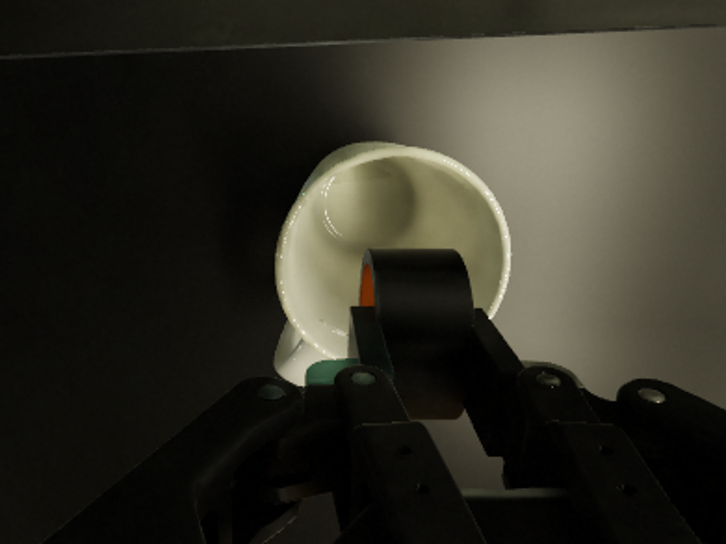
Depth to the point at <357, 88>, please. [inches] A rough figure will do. The depth is 12 in.
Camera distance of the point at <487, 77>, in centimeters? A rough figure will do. Somewhere near 31 cm.
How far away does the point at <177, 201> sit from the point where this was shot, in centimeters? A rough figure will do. That's 31 cm.
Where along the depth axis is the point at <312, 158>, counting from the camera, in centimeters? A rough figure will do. The depth is 31 cm.
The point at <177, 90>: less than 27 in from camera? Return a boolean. True
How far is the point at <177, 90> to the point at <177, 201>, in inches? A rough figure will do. About 2 in.
